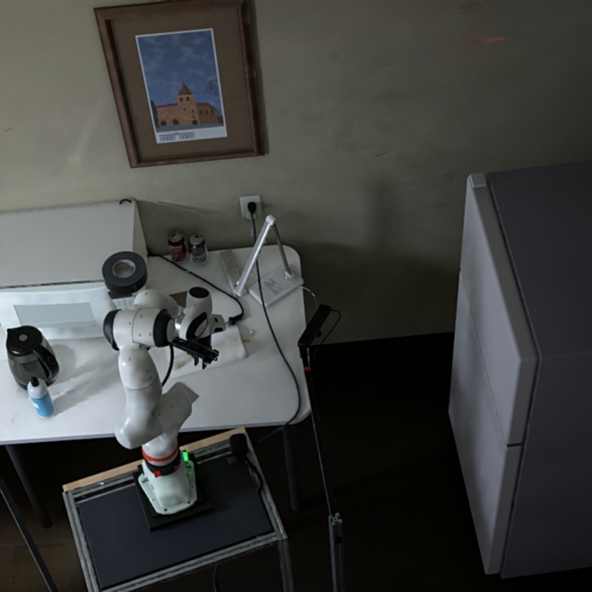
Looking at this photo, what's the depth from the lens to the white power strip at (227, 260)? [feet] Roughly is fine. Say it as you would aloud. Sixteen feet.
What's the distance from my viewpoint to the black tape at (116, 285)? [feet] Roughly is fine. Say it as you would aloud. Fourteen feet.
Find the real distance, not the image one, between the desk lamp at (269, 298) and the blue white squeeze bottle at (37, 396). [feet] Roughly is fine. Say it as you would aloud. Three feet.
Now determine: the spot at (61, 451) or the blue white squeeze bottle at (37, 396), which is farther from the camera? The spot at (61, 451).
